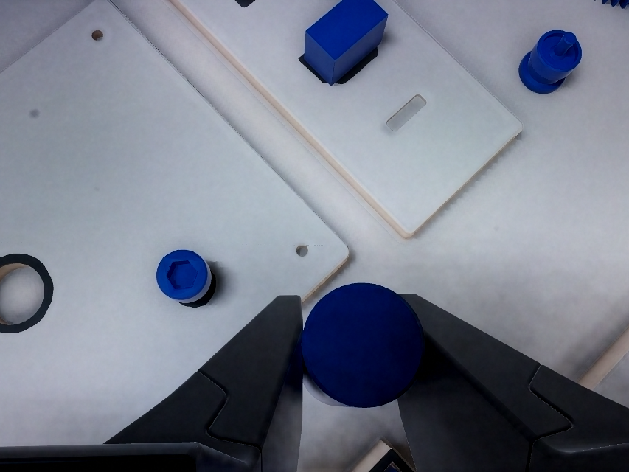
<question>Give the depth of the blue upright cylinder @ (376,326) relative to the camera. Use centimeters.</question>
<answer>8.1 cm</answer>
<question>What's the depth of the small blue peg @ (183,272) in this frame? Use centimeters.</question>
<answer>16.1 cm</answer>
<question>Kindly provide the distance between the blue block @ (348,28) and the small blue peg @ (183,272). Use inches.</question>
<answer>3.2 in</answer>
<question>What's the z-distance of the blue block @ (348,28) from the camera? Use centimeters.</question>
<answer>17.4 cm</answer>
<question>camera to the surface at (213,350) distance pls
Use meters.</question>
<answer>0.171 m</answer>
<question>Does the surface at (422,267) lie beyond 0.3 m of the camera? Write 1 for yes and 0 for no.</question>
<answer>0</answer>
